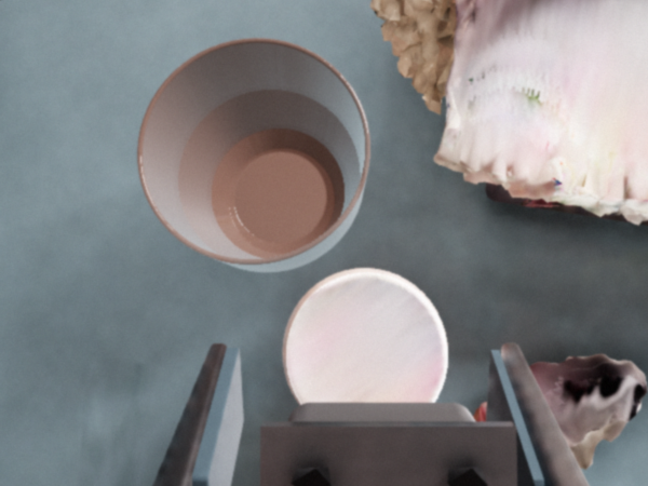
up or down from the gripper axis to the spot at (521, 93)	Up.
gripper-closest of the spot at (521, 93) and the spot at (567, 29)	The spot at (521, 93).
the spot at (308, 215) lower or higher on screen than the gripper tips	Higher.
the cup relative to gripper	Left 3.2 cm, up 2.4 cm and forward 12.0 cm.
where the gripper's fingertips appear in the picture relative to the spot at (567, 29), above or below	Below.
